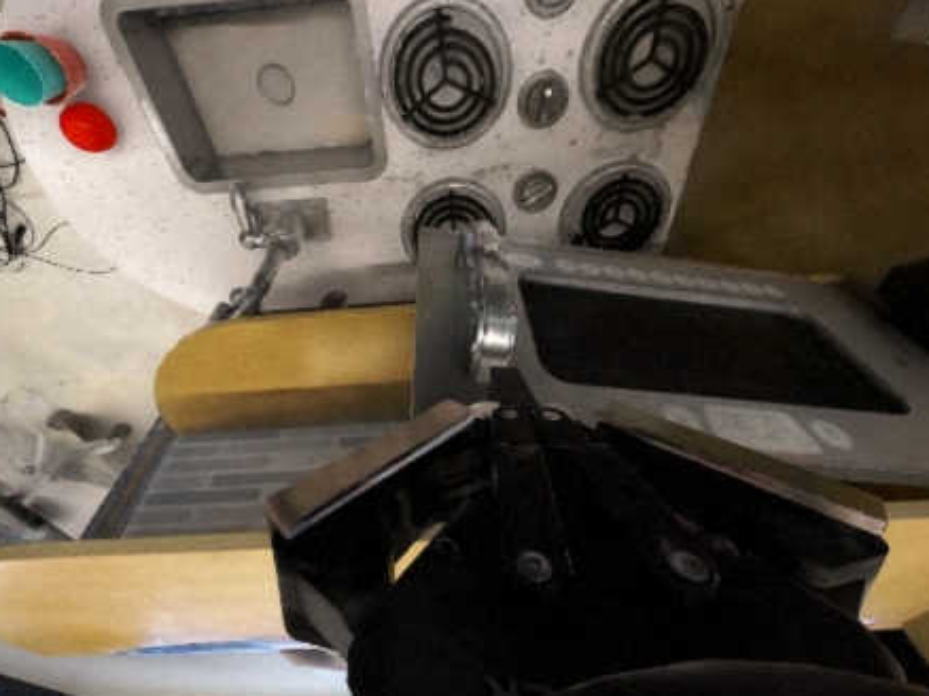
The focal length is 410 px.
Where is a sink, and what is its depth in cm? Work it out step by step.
Location: (266, 73)
Edge pixels: (136, 96), (375, 70)
Size in pixels = √((375 - 136)² + (96 - 70)²) = 240 px
Actual size ≈ 25.4 cm
Depth = focal length × actual size / size in pixels = 410 × 25.4 / 240 = 43.4 cm
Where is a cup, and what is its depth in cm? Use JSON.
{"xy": [75, 77], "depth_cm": 39.8}
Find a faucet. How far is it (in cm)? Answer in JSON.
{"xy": [221, 310], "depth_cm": 45.6}
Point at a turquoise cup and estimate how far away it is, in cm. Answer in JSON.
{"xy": [13, 79], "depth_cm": 38.5}
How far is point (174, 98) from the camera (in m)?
0.47
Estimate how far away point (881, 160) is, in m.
0.27
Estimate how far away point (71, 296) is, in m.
1.27
